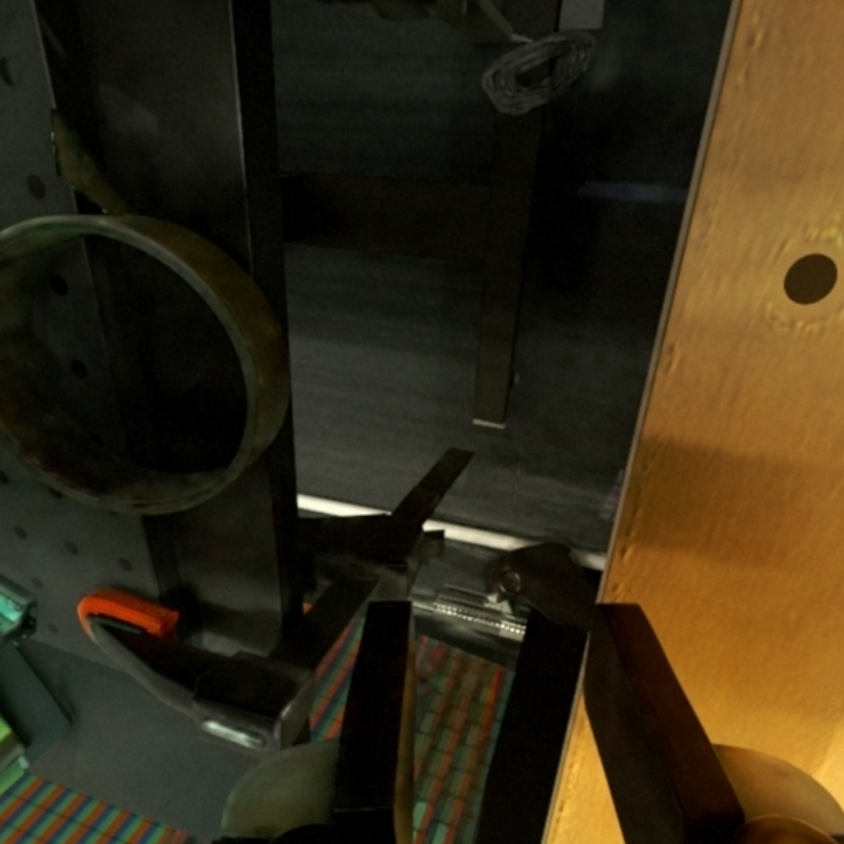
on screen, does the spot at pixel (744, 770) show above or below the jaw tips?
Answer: below
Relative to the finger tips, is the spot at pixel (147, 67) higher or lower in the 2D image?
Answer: higher
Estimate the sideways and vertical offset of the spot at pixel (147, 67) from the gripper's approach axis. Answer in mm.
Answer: left: 85 millimeters / up: 94 millimeters
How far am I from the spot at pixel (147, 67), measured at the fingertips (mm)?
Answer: 165 millimeters
